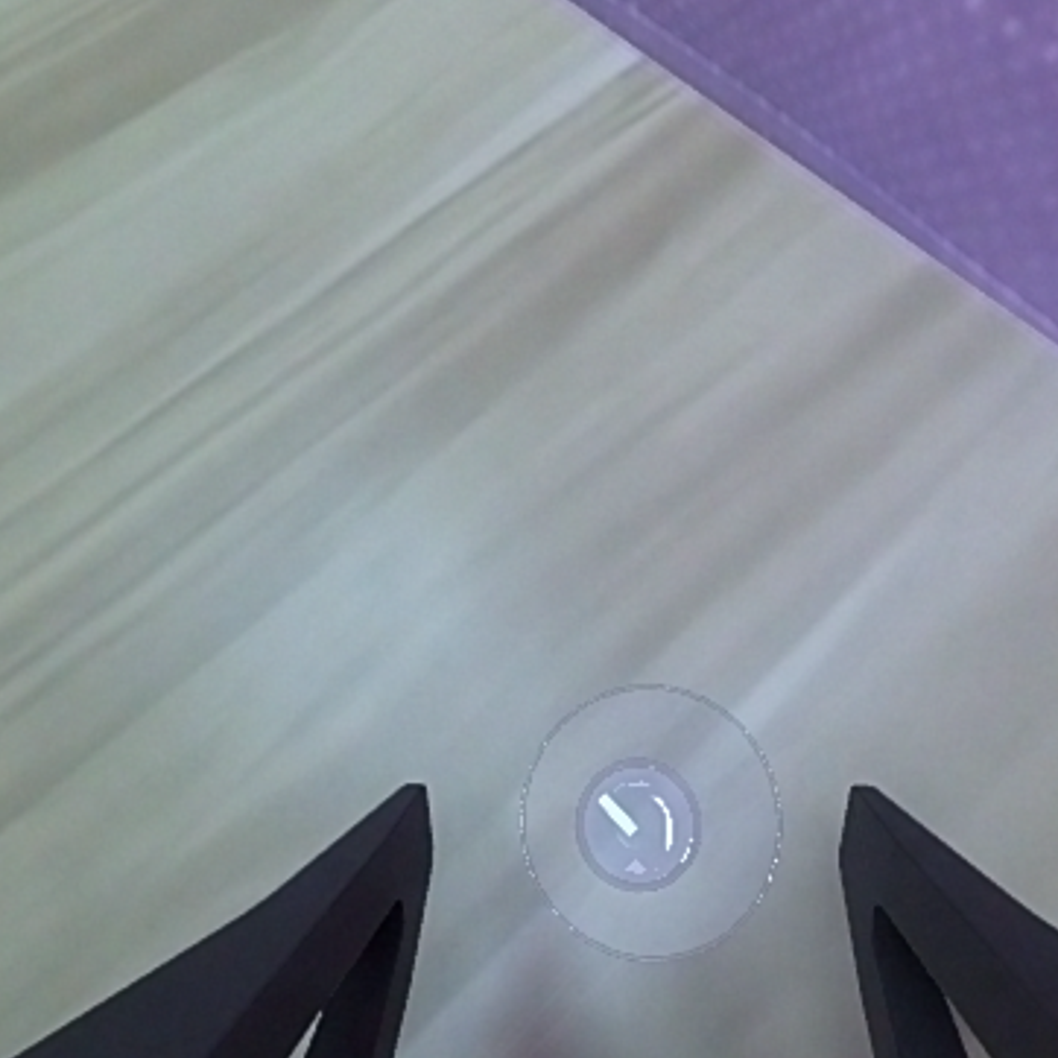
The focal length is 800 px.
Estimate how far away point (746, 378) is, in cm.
18.6
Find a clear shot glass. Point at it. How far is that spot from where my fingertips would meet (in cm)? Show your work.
Where the fingertips would meet: at (634, 822), depth ≈ 11.1 cm
Clear shot glass: at (685, 872), depth ≈ 13.6 cm
Forward = object depth - fingertip depth = 13.6 - 11.1 = 2.5 cm
Right of the fingertips ≈ 1.0 cm
Down from the fingertips ≈ 1.8 cm
Total distance = √(forward² + right² + down²) = √(2.5² + 1.0² + 1.8²) = 3.2 cm
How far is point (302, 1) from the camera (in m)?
0.232
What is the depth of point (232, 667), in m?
0.163
